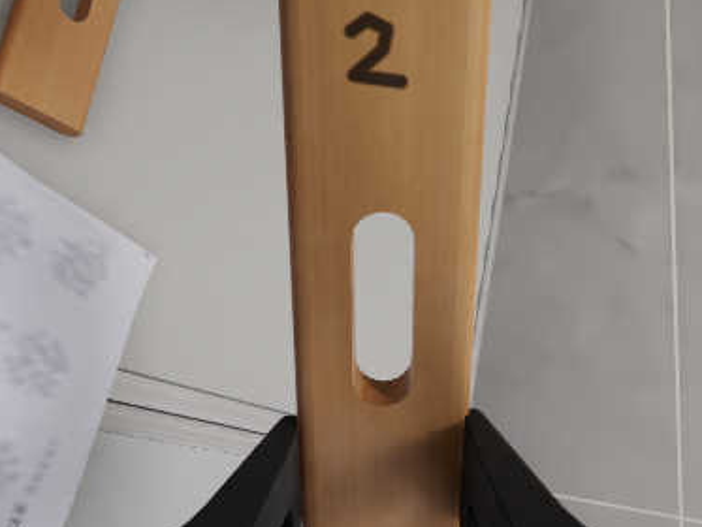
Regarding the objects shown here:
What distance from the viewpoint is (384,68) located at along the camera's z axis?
0.281 ft

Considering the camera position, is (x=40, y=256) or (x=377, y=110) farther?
(x=40, y=256)

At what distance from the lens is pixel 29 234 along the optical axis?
7.65 inches

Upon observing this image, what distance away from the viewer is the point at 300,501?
0.109 meters

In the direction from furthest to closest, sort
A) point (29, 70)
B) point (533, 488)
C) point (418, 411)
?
1. point (29, 70)
2. point (418, 411)
3. point (533, 488)

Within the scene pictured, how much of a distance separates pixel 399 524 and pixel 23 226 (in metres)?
0.144

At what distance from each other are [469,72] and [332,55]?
1.8cm

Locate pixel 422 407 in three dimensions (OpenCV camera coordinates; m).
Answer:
(0.011, 0.022, 0.101)

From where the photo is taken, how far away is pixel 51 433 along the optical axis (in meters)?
0.197

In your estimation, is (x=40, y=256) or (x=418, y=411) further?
(x=40, y=256)

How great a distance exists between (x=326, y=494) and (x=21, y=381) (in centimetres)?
12.3

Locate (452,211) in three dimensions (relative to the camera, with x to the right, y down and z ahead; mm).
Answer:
(14, -7, 91)

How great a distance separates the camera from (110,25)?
0.686ft

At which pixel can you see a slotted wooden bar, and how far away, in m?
[349,96], 0.087 m

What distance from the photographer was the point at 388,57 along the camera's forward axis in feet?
0.280

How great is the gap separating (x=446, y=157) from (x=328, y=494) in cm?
5.8

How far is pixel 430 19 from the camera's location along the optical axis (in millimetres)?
83

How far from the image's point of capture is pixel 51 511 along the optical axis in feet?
0.644
